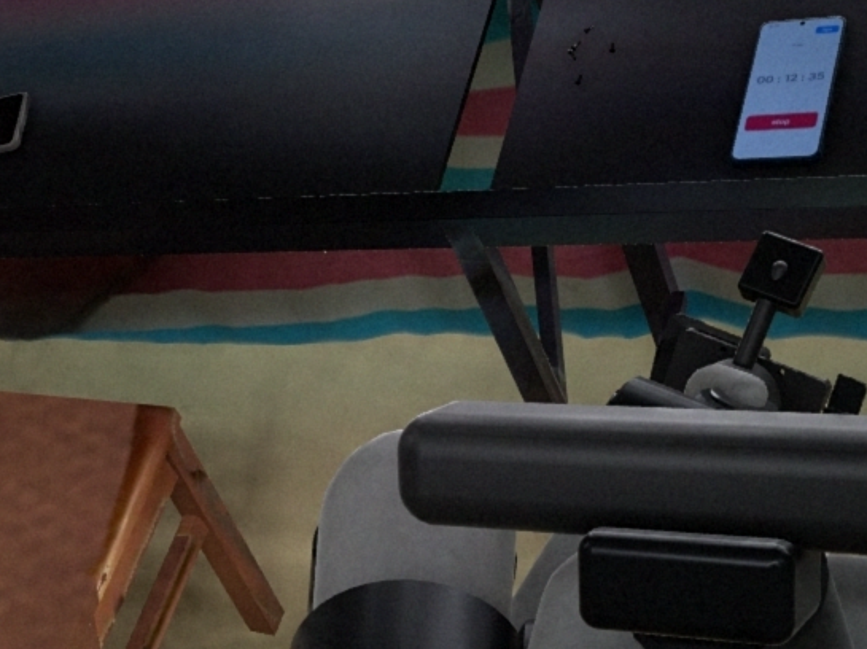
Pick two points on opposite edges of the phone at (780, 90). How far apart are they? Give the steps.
Real span ≈ 7.9 cm
Edges: (746, 83), (833, 101)
Span in the image = √((833 − 746)² + (101 − 83)²) = 89 px
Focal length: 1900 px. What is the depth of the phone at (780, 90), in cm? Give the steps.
Distance from the camera = focal length × real span / span in the image = 1900 × 7.9 / 89 = 168.7 cm
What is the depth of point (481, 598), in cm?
74.6
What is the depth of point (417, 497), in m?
0.549
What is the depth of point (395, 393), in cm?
254.6
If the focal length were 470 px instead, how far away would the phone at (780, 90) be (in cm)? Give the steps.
Distance from the camera = focal length × real span / span in the image = 470 × 7.9 / 89 = 41.7 cm
